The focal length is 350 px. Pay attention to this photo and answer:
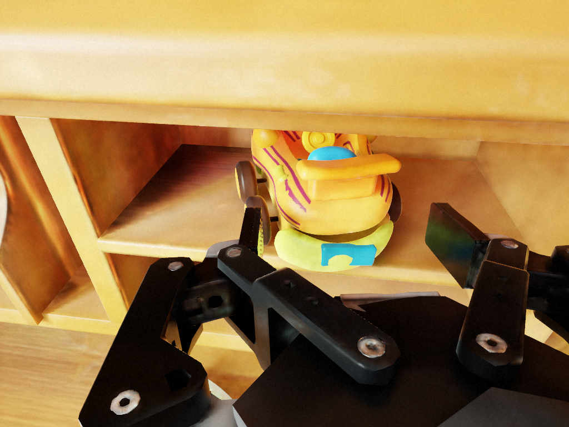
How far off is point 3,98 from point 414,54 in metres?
0.107

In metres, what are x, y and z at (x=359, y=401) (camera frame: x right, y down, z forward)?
(0.015, 0.037, 0.069)

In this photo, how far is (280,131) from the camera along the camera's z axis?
200mm

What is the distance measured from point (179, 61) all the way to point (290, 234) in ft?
0.358

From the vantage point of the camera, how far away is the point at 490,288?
0.091m

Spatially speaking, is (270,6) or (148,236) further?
(148,236)

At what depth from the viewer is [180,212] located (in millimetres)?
234

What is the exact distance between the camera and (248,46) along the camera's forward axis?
8.0 centimetres

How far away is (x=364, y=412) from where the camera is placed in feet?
0.221

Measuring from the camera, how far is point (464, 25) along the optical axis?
78mm

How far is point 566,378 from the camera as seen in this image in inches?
2.94

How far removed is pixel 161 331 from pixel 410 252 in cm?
15.6

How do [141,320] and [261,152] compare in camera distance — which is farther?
[261,152]

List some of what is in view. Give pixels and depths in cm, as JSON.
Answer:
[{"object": "orange toy car", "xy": [345, 193], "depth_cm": 16.6}]

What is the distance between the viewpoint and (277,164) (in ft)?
0.635

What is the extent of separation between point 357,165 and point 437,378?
0.105 m

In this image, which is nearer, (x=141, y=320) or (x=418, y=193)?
(x=141, y=320)

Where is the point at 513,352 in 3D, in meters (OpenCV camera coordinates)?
(0.047, 0.029, 0.072)
